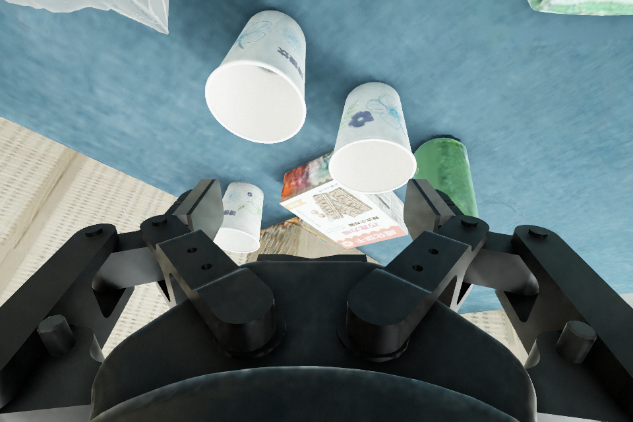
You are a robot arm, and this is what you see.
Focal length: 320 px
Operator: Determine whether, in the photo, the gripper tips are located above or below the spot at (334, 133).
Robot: below
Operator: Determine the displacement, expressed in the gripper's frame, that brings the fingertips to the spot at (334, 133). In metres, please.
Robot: 0.023 metres to the right, 0.026 metres down, 0.217 metres forward
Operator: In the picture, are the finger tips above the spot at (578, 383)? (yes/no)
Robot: yes
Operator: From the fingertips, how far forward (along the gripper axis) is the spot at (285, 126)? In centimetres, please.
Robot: approximately 12.3 centimetres
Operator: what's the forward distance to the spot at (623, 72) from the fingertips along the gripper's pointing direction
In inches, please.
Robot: approximately 5.9 inches
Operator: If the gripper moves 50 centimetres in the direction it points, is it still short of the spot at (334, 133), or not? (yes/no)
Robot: no
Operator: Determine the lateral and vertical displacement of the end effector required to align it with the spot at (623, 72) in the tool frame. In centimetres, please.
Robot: 25.3 centimetres to the right, 4.2 centimetres up
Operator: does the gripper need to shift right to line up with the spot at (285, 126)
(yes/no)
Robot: no
